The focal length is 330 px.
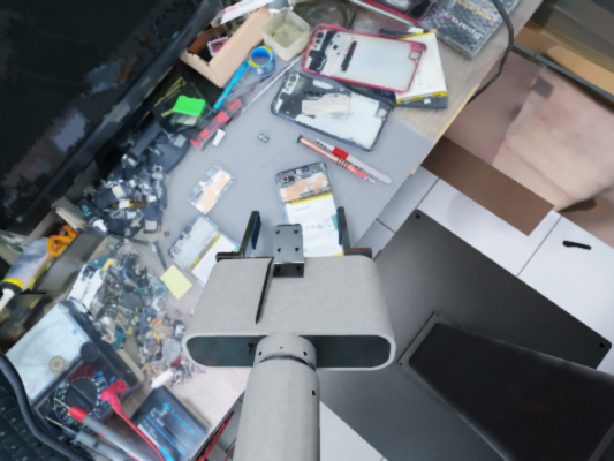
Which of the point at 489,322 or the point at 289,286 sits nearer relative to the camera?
the point at 289,286

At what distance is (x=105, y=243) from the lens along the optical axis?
0.461 m

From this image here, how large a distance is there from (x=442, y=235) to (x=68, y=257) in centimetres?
84.4

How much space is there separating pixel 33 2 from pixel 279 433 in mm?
402

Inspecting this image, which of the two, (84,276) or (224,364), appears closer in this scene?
(224,364)

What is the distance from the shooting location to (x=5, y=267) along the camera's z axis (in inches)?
17.10

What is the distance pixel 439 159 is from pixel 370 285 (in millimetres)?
1092

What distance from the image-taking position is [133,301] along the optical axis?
438 mm

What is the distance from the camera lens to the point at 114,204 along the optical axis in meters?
0.457

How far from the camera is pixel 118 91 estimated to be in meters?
0.387

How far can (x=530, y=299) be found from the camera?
2.881 feet

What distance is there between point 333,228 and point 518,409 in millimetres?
311

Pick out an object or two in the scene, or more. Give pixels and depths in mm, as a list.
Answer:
- red-rimmed phone back cover (386, 65): 469 mm
- black-rimmed phone back cover (362, 114): 466 mm

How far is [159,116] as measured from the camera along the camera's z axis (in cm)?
46.8

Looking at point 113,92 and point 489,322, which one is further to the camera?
point 489,322

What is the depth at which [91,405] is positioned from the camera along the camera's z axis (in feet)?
1.253

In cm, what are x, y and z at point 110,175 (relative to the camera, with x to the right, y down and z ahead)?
(-27.9, -7.7, 45.8)

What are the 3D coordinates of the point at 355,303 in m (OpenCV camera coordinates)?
(0.037, 0.057, 0.260)
